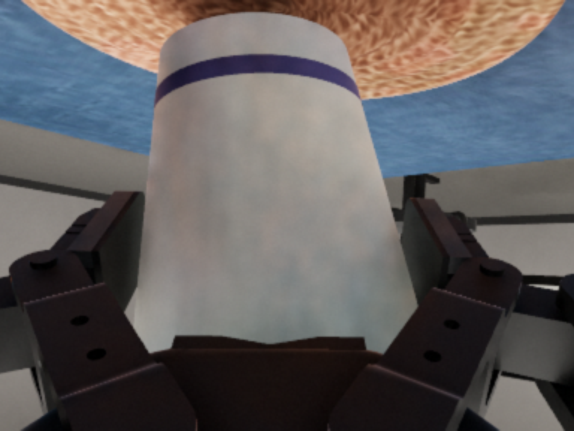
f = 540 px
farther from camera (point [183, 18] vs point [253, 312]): point [183, 18]
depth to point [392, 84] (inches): 8.1
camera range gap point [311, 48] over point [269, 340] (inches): 1.1
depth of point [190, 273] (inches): 4.6
